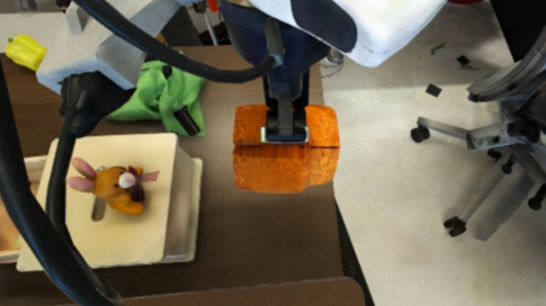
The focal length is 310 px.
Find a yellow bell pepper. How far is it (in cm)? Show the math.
Pixel: (17, 48)
Endpoints: (17, 64), (31, 37)
Apparent size = √((31 - 17)² + (64 - 37)²) = 30 px
True size ≈ 5.2 cm
Depth = focal length · true size / apparent size = 310 · 5.2 / 30 = 53.7 cm
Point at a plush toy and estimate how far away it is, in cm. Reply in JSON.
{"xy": [98, 183], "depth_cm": 31.6}
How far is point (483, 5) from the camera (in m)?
1.606
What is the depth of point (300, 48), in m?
0.181
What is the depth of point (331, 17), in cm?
11.9
